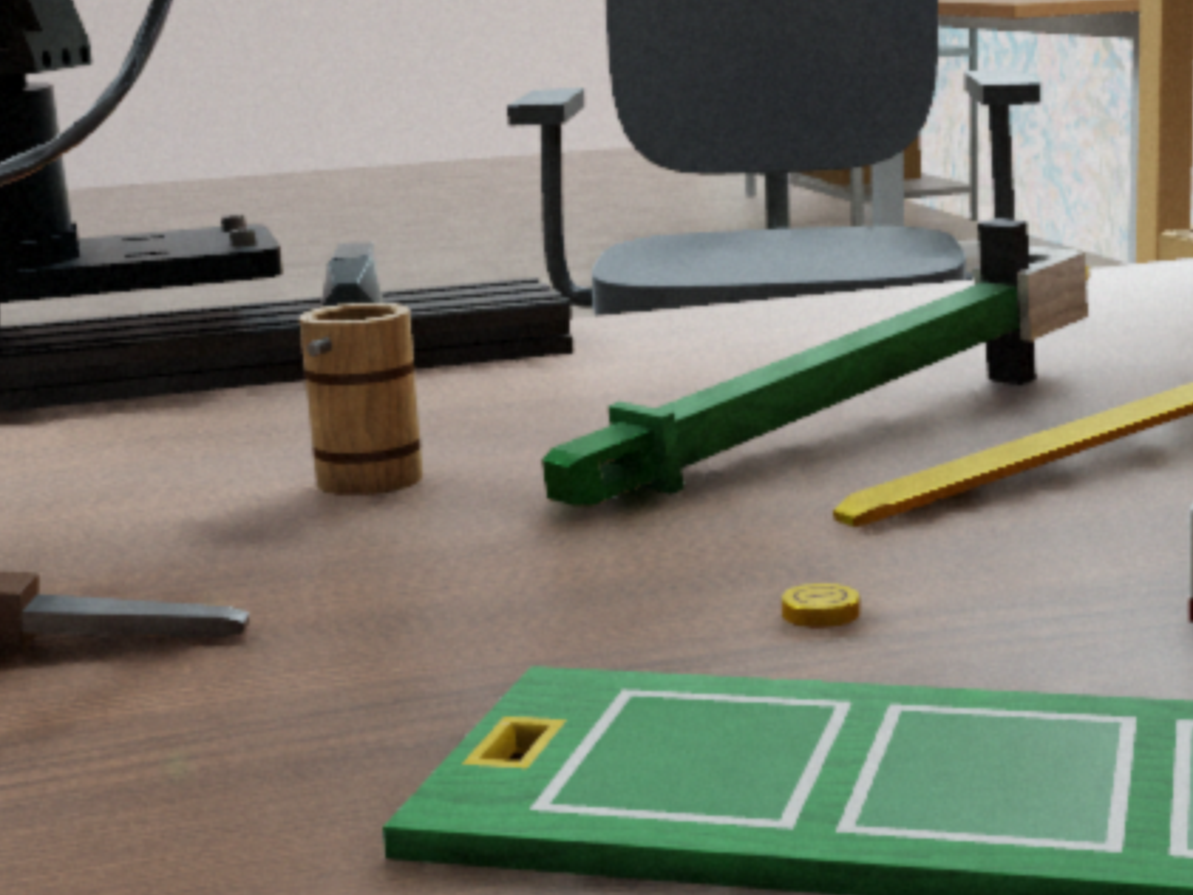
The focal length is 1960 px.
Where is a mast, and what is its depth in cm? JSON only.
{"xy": [624, 454], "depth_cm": 51.6}
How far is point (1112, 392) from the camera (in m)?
0.62
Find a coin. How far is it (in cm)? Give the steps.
Location: (845, 601)
Edge pixels: (782, 606), (860, 606)
Size in pixels = 860 − 782 = 78 px
True size ≈ 1.7 cm
Distance = focal length × true size / size in pixels = 1960 × 1.7 / 78 = 42.7 cm
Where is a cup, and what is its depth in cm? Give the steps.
Location: (358, 423)
Edge pixels: (353, 303), (369, 495)
Size in pixels = √((369 − 353)² + (495 − 303)²) = 193 px
True size ≈ 5.6 cm
Distance = focal length × true size / size in pixels = 1960 × 5.6 / 193 = 56.9 cm
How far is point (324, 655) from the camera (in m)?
0.42
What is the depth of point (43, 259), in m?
0.66
